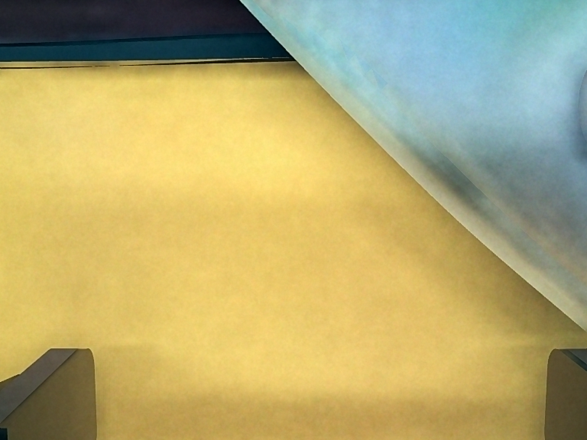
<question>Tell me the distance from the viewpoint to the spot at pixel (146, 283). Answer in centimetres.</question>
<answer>The depth is 13.7cm.</answer>
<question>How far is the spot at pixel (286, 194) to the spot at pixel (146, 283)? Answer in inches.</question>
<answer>About 1.4in apart.</answer>
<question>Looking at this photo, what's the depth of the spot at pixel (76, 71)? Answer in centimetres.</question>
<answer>About 13.2cm.</answer>
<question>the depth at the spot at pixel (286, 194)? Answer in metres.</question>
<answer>Approximately 0.135m.</answer>
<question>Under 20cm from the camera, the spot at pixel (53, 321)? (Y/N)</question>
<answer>Y</answer>
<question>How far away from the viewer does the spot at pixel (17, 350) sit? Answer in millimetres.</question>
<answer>The depth is 138mm.</answer>
